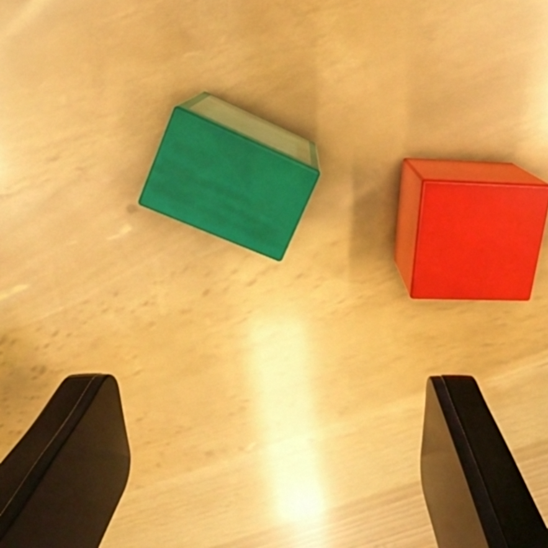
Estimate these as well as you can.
Q1. With the gripper opened to 8.3 cm, will the red block located at x=485, y=223 fit between the fingers?
A: Yes
B: No
A1. A: Yes

Q2. Planning a pinch grasp on the green block located at x=200, y=156: how wide is it?
A: 3.9 cm
B: 7.0 cm
A2. A: 3.9 cm

Q3. Give the depth of the red block located at x=485, y=223 relative to the camera.
A: 14.1 cm
B: 59.5 cm
C: 29.0 cm
D: 122.3 cm
A3. A: 14.1 cm

